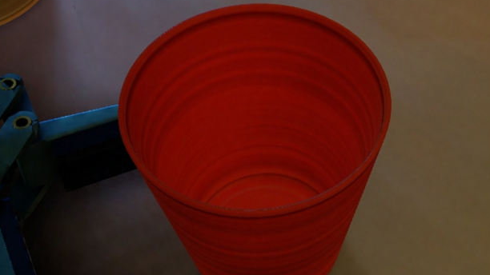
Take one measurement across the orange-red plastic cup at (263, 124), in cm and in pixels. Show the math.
True size ~ 8.7 cm
Edges: (197, 14), (339, 250)
Apparent size = sqrt((339 - 197)**2 + (250 - 14)**2) = 275 px
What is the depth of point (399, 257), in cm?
27.1
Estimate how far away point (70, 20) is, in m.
0.346
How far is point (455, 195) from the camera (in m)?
0.288
